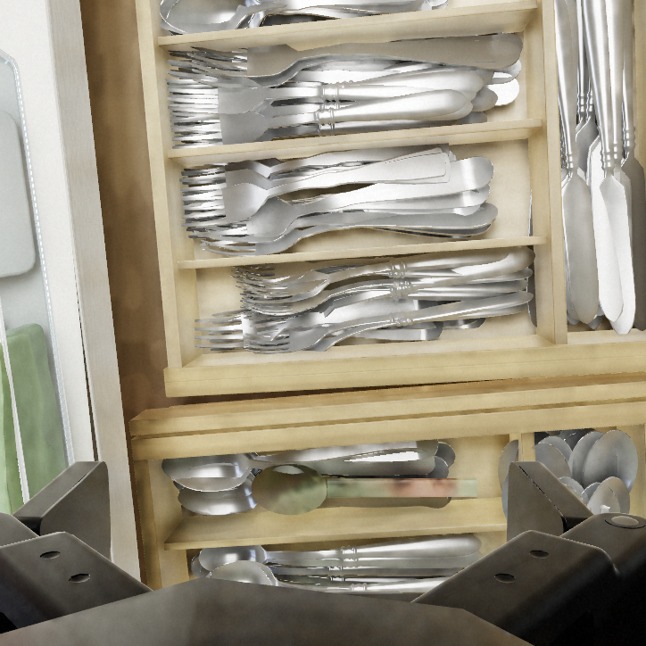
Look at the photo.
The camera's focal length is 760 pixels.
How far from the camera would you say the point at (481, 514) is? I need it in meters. 0.487 m
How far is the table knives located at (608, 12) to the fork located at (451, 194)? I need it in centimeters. 13.9 cm
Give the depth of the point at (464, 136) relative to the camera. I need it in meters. 0.460 m
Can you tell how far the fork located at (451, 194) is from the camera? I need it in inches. 19.1 in
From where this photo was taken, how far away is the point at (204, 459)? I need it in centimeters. 50.3 cm
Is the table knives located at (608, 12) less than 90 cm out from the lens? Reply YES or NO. YES
